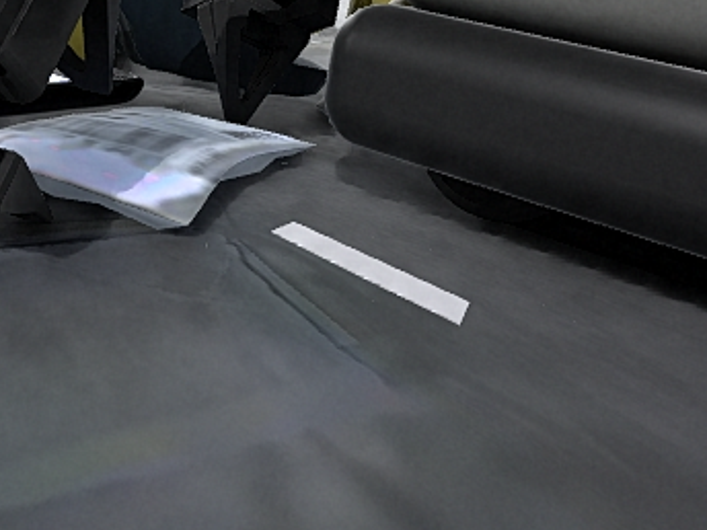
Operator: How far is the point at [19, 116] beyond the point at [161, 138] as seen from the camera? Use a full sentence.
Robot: The point at [19, 116] is more remote from the camera than the point at [161, 138] by 0.066 m.
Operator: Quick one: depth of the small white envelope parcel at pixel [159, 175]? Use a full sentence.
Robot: The camera sees the small white envelope parcel at pixel [159, 175] at a depth of 0.304 m.
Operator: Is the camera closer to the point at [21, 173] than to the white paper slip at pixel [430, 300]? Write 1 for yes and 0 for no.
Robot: 1
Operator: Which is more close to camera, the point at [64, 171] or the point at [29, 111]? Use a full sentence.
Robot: Of the two, the point at [64, 171] and the point at [29, 111], the one nearest the camera is the point at [64, 171].
